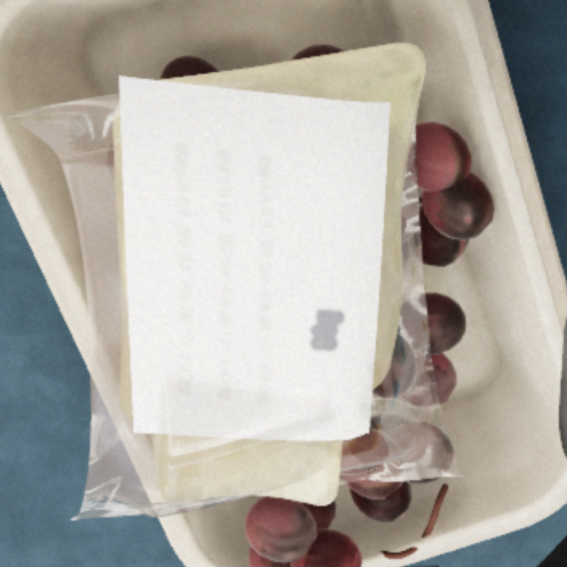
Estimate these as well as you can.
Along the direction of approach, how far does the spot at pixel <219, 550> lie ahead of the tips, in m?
0.117 m
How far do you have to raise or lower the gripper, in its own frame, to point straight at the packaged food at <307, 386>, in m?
0.036 m down
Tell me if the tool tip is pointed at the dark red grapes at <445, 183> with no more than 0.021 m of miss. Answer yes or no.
no
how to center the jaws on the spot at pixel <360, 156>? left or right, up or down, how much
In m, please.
0.021 m right; 0.014 m up
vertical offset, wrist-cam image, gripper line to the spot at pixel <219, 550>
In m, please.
0.110 m down
